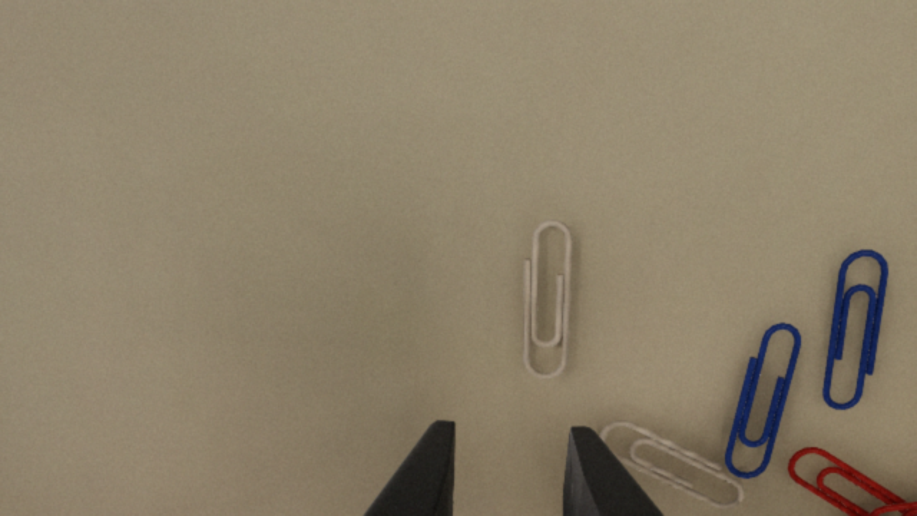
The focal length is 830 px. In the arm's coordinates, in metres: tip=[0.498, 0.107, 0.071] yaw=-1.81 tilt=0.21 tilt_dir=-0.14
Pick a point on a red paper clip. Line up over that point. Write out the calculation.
Red paper clip: pixel (847, 470)
Spot straight below the gripper: (511, 384)
Offset right in the image ≈ 0.056 m
Offset up in the image ≈ -0.011 m
Image right, in the arm's axes = (cos(yaw), sin(yaw)) = (cos(-1.81), sin(-1.81)) = (-0.237, -0.972)
Image up, in the arm's axes = (-sin(yaw), cos(yaw)) = (0.972, -0.237)
Move = offset right × image right + offset up × image up = 0.056 × (-0.237, -0.972) + (-0.011) × (0.972, -0.237) = (-0.024, -0.052) m
New position = tip + move = (0.498, 0.107) + (-0.024, -0.052) = (0.474, 0.055) m
Length of the move = √((-0.024)² + (-0.052)²) = 0.057 m
Already lined up (within 0.02 m)? 0.057 ≥ 0.02, so no
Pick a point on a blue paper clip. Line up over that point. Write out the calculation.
Blue paper clip: pixel (871, 317)
Spot straight below the gripper: (511, 384)
Offset right in the image ≈ 0.056 m
Offset up in the image ≈ 0.016 m
Image right, in the arm's axes = (cos(yaw), sin(yaw)) = (cos(-1.81), sin(-1.81)) = (-0.237, -0.972)
Image up, in the arm's axes = (-sin(yaw), cos(yaw)) = (0.972, -0.237)
Move = offset right × image right + offset up × image up = 0.056 × (-0.237, -0.972) + 0.016 × (0.972, -0.237) = (0.002, -0.058) m
New position = tip + move = (0.498, 0.107) + (0.002, -0.058) = (0.500, 0.049) m
Length of the move = √(0.002² + (-0.058)²) = 0.058 m
Already lined up (within 0.02 m)? 0.058 ≥ 0.02, so no
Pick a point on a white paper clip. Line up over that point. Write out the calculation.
White paper clip: pixel (529, 290)
Spot straight below the gripper: (511, 384)
Offset right in the image ≈ 0.002 m
Offset up in the image ≈ 0.018 m
Image right, in the arm's axes = (cos(yaw), sin(yaw)) = (cos(-1.81), sin(-1.81)) = (-0.237, -0.972)
Image up, in the arm's axes = (-sin(yaw), cos(yaw)) = (0.972, -0.237)
Move = offset right × image right + offset up × image up = 0.002 × (-0.237, -0.972) + 0.018 × (0.972, -0.237) = (0.017, -0.006) m
New position = tip + move = (0.498, 0.107) + (0.017, -0.006) = (0.515, 0.101) m
Length of the move = √(0.017² + (-0.006)²) = 0.018 m
Already lined up (within 0.02 m)? 0.018 < 0.02, so yes
